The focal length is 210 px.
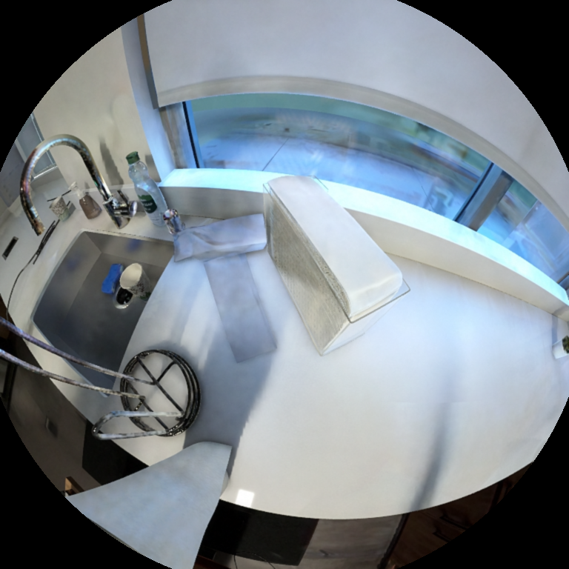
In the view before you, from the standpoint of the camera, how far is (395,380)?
328 mm

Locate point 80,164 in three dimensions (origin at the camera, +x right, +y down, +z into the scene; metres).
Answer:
(-0.725, -0.425, 0.404)

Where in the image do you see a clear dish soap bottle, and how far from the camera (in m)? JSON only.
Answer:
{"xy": [140, 171], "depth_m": 0.360}

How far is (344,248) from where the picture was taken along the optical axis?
0.242 metres

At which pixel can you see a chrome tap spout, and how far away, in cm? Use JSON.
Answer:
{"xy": [107, 195], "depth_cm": 41.7}

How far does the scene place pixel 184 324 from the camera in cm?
37.4

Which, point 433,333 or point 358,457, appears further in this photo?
point 433,333

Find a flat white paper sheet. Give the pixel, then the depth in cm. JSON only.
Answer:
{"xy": [244, 315], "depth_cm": 38.8}

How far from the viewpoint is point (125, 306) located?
22.40 inches

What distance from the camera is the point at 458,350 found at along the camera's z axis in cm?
35.0

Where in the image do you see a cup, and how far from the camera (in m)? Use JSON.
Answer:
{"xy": [60, 211], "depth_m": 0.516}

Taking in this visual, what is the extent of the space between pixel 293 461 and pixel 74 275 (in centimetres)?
96.0

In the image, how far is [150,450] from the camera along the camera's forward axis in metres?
0.241

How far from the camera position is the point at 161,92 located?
28.1 cm

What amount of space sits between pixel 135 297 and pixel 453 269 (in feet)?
3.212

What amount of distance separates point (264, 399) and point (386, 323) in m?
0.275

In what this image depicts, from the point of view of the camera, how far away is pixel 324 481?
0.236m

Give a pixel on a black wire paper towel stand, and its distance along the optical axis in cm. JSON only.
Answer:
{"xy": [122, 393], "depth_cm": 20.8}

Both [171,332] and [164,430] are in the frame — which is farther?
[171,332]

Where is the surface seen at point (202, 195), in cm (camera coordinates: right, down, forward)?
(-20.1, -21.9, 45.9)

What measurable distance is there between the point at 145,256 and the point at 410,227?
0.779 m

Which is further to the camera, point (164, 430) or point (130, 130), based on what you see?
point (130, 130)
